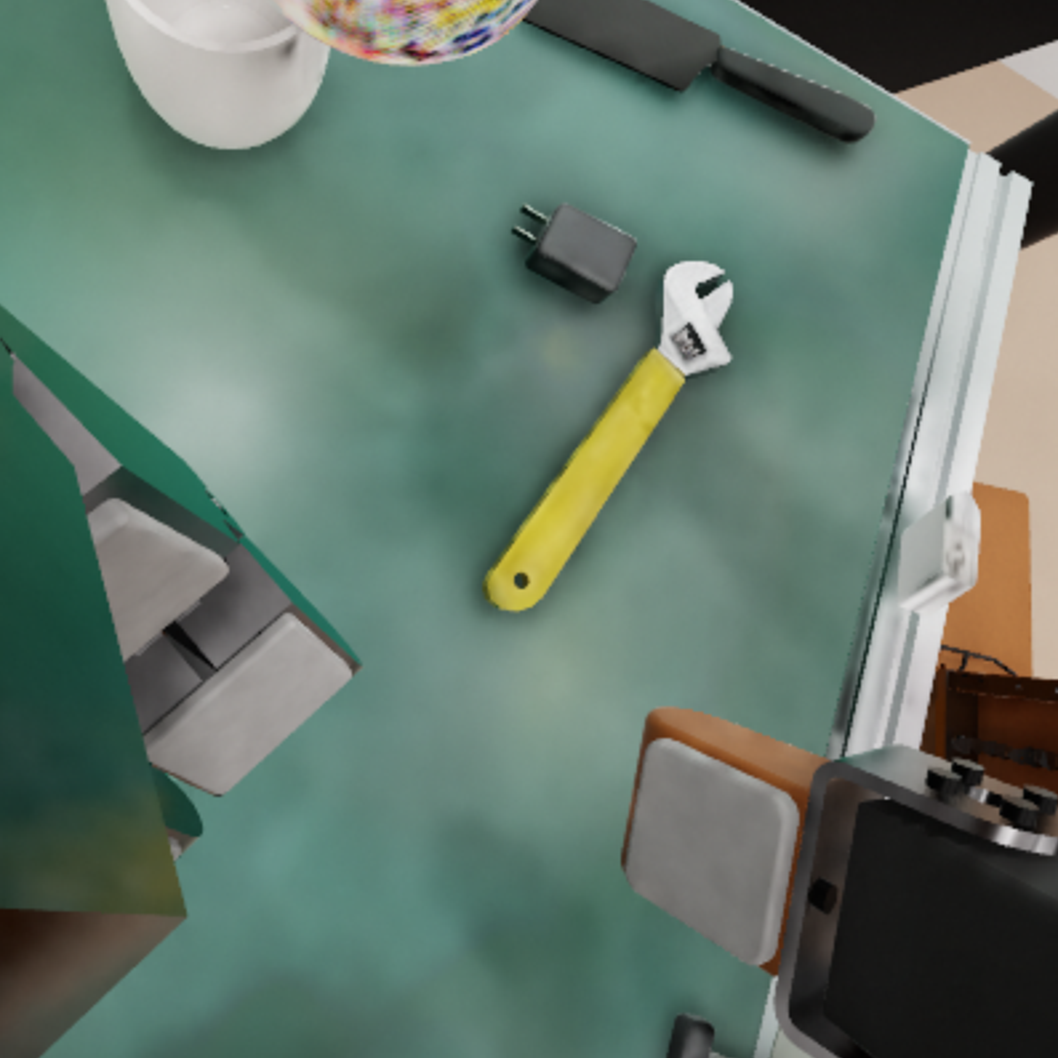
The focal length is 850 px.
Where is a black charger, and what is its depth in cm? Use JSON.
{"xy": [595, 259], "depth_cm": 39.2}
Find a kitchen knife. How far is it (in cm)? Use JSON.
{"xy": [574, 1], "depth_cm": 43.4}
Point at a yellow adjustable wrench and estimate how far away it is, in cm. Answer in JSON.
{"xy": [582, 478], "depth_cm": 38.1}
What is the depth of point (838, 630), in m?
0.41
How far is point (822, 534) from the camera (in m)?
0.42
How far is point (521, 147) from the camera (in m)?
0.42
